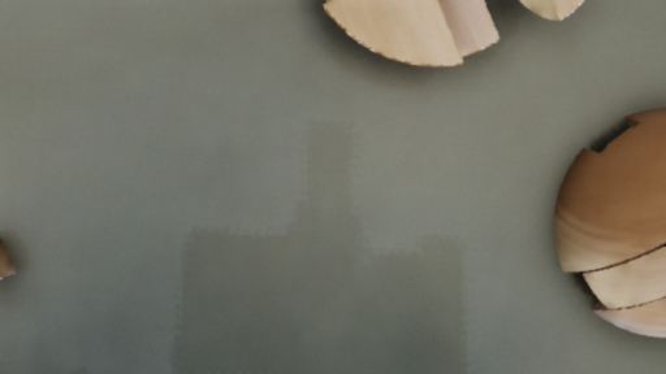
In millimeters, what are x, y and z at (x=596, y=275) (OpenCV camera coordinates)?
(63, 21, 148)

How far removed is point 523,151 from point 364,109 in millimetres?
42

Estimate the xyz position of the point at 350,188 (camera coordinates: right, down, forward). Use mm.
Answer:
(4, 0, 156)

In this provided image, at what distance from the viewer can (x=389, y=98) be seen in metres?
0.15

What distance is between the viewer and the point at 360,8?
0.13 m

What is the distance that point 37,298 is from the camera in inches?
6.18

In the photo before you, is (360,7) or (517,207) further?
(517,207)

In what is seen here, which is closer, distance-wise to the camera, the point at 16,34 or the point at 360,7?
the point at 360,7

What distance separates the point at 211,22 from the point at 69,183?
54 mm

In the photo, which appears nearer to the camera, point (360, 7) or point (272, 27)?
point (360, 7)

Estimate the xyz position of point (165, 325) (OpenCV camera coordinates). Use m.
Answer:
(-0.043, 0.035, 0.158)

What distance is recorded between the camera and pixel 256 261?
0.516ft

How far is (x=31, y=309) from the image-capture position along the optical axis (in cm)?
15.7

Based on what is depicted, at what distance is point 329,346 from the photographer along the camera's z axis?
0.16 meters

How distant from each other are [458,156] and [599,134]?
0.04 metres

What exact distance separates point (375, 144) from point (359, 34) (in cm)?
3.5

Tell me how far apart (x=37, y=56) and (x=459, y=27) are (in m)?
0.10

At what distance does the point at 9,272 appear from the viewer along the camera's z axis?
0.15 m

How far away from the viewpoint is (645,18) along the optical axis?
6.10 inches

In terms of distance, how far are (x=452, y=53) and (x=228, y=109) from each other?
58 millimetres

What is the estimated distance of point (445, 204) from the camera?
157mm
